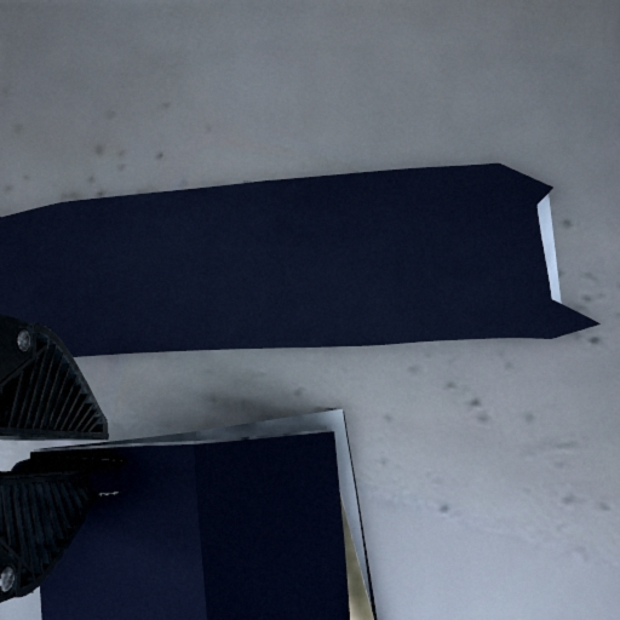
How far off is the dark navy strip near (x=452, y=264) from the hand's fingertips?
13.3cm
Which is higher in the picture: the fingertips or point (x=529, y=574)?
the fingertips
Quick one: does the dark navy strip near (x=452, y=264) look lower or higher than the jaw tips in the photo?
higher
